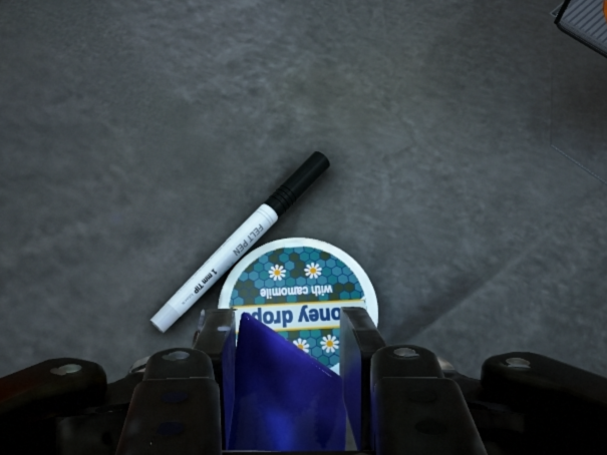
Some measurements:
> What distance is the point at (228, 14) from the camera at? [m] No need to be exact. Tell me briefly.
About 0.42 meters from the camera.
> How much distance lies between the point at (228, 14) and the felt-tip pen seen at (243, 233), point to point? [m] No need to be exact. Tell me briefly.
~0.18 meters
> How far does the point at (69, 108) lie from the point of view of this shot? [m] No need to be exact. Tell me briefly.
It's about 0.38 meters away.
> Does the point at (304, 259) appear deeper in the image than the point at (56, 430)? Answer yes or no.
yes
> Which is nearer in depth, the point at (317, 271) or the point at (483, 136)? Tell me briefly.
It looks like the point at (317, 271) is nearer.
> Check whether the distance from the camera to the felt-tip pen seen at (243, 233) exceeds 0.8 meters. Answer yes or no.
no
